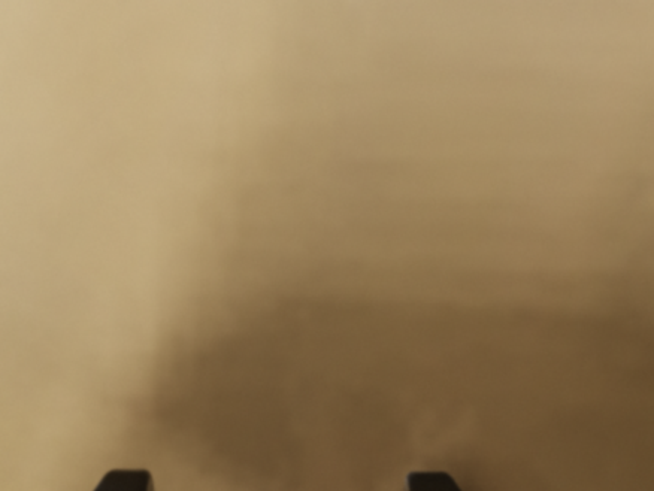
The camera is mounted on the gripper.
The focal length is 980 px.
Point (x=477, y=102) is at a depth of 107 mm.
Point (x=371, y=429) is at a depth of 114 mm.
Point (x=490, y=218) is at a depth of 108 mm.
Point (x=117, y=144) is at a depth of 122 mm.
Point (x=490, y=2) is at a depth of 106 mm.
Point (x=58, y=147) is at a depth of 125 mm.
